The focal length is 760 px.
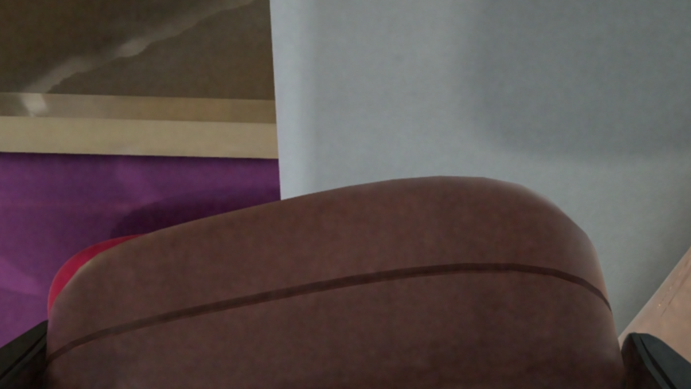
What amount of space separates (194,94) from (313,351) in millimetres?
201

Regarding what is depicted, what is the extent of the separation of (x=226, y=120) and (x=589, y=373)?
8.24 inches

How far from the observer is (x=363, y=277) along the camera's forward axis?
7.3 cm

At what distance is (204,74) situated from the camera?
0.266 metres

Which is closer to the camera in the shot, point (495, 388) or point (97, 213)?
point (495, 388)

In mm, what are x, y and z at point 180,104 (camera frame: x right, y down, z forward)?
(-56, -31, 262)

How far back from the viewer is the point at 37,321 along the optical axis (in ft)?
2.300

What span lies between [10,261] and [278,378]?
607mm

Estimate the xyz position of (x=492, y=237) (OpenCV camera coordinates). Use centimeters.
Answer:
(1.4, 0.4, 7.4)

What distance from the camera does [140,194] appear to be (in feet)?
1.801

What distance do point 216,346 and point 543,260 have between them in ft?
0.109

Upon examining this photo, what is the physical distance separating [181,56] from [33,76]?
0.050 m

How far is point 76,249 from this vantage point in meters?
0.603

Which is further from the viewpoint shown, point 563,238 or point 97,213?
point 97,213

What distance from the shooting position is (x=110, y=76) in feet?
0.864

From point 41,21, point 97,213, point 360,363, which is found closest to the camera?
point 360,363

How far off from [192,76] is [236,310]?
0.661ft

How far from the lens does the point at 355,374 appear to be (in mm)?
69

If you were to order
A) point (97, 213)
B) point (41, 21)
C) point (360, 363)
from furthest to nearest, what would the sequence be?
point (97, 213), point (41, 21), point (360, 363)

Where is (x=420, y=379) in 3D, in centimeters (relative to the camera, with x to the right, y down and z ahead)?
(0.7, 1.7, 6.9)

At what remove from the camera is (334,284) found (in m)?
0.073

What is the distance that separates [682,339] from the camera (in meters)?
0.194
